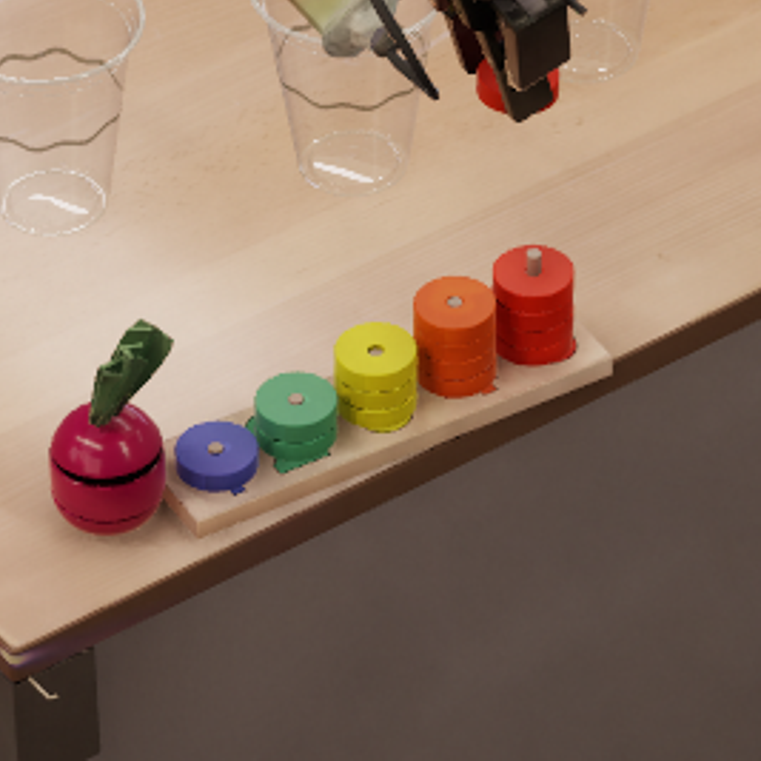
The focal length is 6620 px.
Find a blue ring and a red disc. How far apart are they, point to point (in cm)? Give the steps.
Blue ring: pixel (240, 460), depth ≈ 291.3 cm
Red disc: pixel (508, 289), depth ≈ 295.5 cm
Offset in the image plane ≈ 13.9 cm
Depth offset = 295.5 − 291.3 = 4.2 cm
Straight-line distance = √(offset in the image plane² + depth offset²) = √(13.9² + 4.2²) = 14.5 cm
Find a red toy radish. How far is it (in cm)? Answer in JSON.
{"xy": [95, 451], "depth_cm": 287.3}
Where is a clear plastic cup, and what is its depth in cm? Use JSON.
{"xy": [52, 112], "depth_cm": 300.6}
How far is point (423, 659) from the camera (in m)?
3.03
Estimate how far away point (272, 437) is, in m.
2.92
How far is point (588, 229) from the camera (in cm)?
307.1
